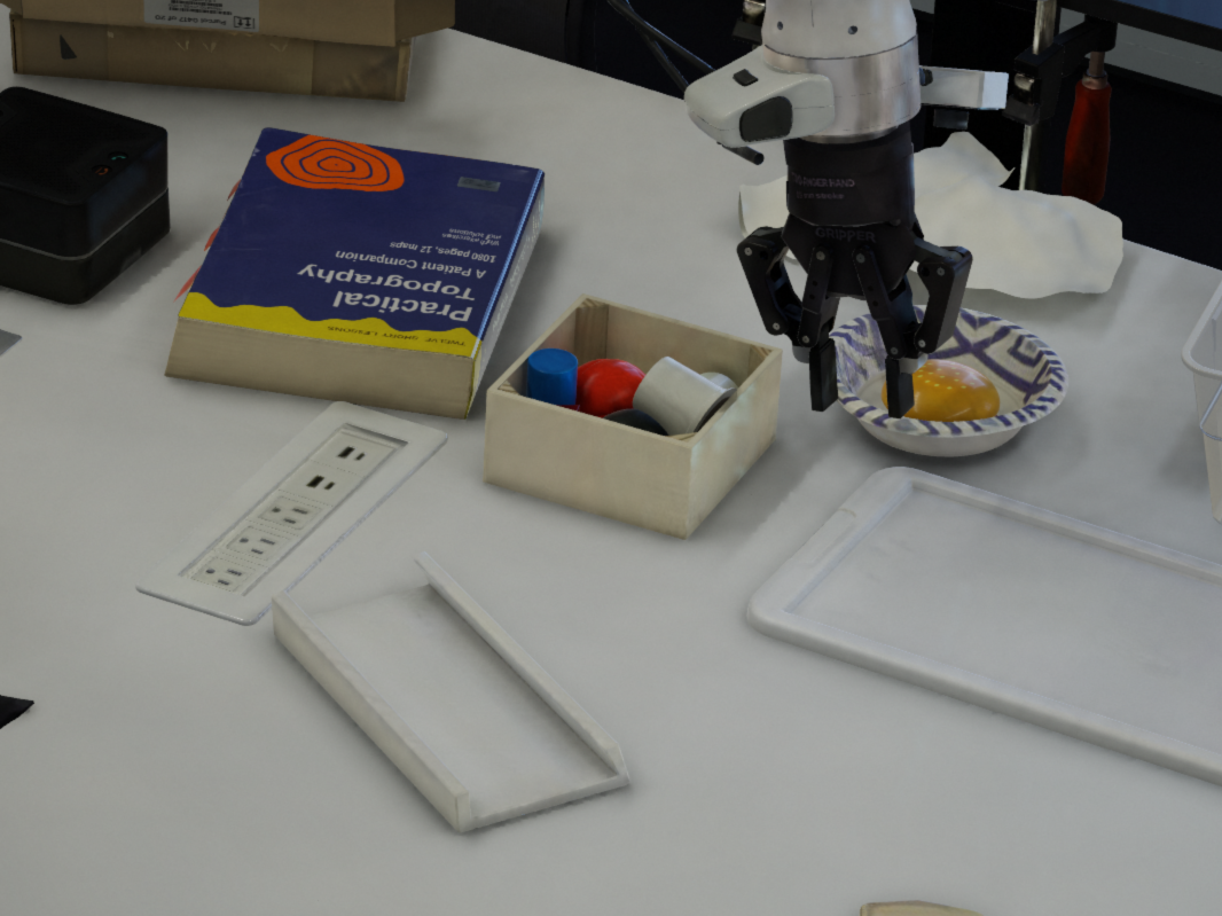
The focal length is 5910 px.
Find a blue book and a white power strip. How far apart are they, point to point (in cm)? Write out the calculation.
Blue book: at (269, 306), depth ≈ 355.7 cm
White power strip: at (350, 474), depth ≈ 348.2 cm
Difference across the image ≈ 11.4 cm
Depth difference = 355.7 − 348.2 = 7.5 cm
Straight-line distance = √(difference across the image² + depth difference²) = √(11.4² + 7.5²) = 13.6 cm
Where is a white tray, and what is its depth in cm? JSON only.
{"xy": [382, 672], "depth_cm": 329.1}
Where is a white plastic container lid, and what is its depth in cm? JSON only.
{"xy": [1214, 680], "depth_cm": 334.1}
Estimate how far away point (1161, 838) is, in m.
3.21
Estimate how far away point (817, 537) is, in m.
3.44
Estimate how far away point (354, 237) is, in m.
3.63
